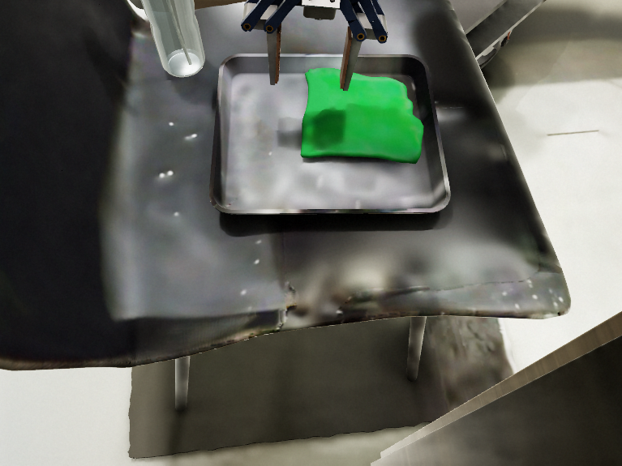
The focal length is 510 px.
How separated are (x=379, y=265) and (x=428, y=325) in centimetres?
48.3

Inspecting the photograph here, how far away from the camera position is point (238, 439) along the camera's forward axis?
2.624ft

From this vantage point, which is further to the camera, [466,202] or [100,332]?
[466,202]

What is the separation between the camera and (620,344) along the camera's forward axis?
17.8 cm

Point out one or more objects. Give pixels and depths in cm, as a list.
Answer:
- green cloth (388, 111): 50.7 cm
- clear spray bottle (188, 57): 53.5 cm

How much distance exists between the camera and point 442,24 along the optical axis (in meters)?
0.597

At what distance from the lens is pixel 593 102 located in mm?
1152

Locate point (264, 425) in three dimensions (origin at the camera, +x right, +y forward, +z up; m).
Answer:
(-0.073, 0.810, -0.306)

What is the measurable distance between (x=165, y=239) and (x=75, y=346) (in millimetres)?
142

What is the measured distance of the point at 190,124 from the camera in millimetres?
534

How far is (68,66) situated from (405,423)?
0.686 m

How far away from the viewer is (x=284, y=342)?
873mm

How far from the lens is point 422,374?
33.56 inches

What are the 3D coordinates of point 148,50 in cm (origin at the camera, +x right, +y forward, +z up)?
(-18.3, 57.6, 20.6)

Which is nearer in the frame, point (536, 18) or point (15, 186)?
point (15, 186)

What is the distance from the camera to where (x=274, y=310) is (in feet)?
1.391

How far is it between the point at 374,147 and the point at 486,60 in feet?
2.641

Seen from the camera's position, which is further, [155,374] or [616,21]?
[616,21]
